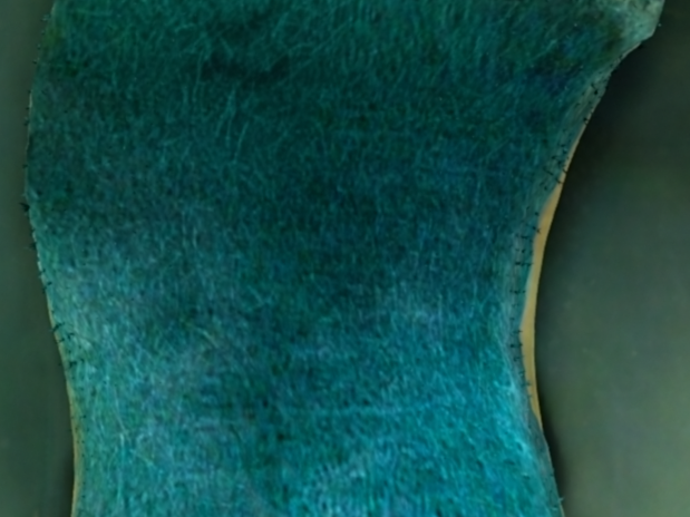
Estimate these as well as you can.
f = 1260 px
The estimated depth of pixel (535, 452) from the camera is 150 millimetres.
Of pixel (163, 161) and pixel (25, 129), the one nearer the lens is pixel (163, 161).
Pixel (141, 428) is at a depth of 149 millimetres.
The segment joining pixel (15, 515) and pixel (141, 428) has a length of 32 millimetres.
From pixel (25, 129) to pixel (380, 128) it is 53 millimetres.
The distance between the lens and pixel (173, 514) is 147 millimetres.
